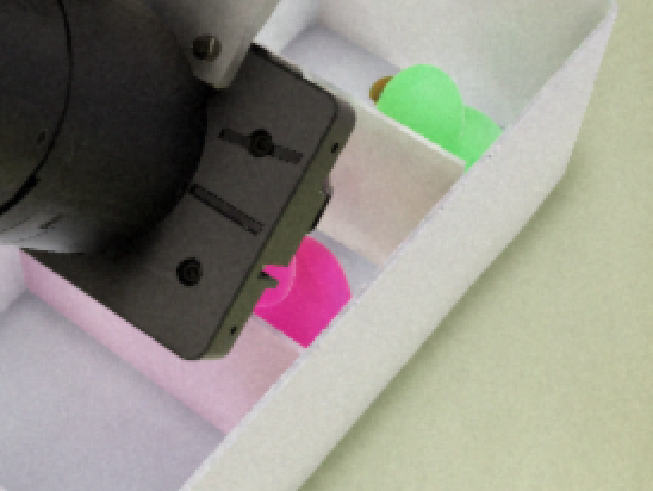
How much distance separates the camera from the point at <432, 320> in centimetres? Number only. 40.4
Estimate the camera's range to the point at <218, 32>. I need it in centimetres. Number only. 27.9
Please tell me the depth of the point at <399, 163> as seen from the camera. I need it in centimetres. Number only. 38.1
